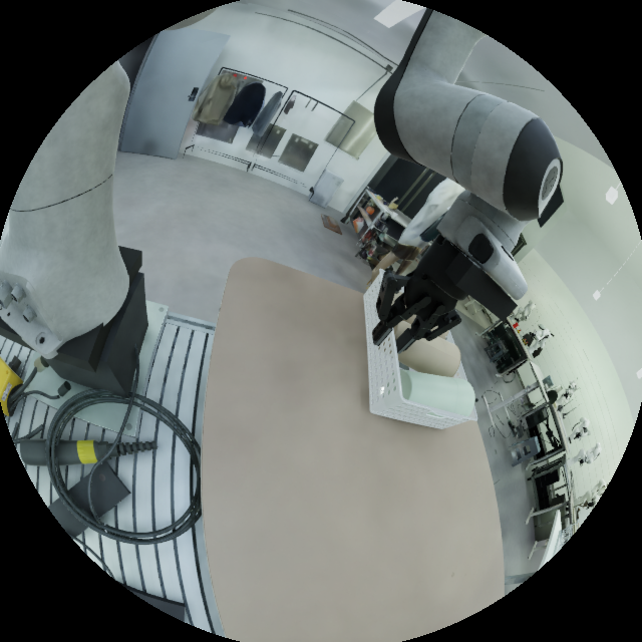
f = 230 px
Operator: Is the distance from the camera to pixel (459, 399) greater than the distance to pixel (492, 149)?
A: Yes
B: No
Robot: A: Yes
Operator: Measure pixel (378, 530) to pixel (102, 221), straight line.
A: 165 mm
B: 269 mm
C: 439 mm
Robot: C: 439 mm
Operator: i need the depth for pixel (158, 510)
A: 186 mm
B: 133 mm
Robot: A: 186 mm
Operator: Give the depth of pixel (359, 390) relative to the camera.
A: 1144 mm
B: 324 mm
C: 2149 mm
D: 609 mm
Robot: B: 324 mm
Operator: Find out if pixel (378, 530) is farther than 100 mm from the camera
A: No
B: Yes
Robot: B: Yes
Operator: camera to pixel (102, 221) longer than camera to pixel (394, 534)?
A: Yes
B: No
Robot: B: No
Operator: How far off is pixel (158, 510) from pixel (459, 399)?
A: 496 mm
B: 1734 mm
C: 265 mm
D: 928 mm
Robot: A: 496 mm
